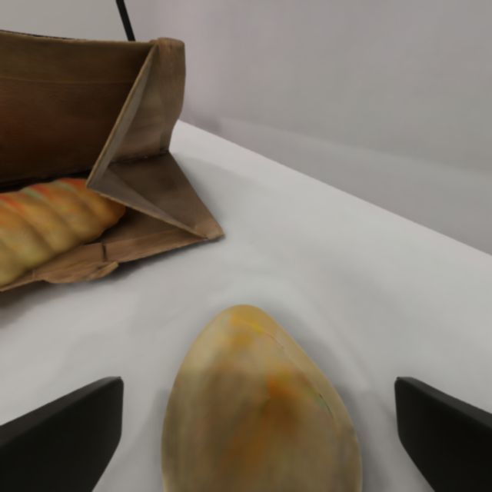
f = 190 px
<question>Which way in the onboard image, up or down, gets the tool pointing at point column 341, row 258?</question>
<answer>up</answer>
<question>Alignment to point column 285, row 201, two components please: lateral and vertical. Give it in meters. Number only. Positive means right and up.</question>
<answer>(0.040, 0.119)</answer>
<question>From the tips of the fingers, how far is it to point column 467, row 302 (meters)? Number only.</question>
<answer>0.153</answer>
